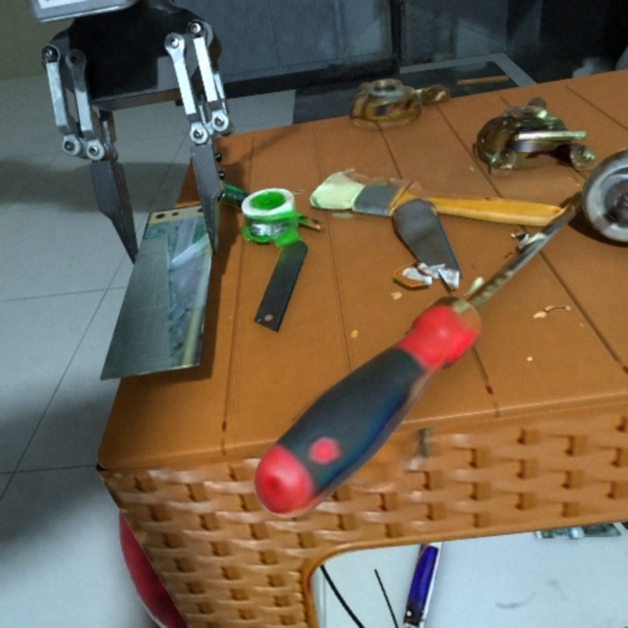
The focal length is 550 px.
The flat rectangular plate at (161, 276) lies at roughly 30.3 cm from the camera.
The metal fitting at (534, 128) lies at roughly 41.2 cm from the camera.
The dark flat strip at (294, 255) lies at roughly 36.3 cm from the camera.
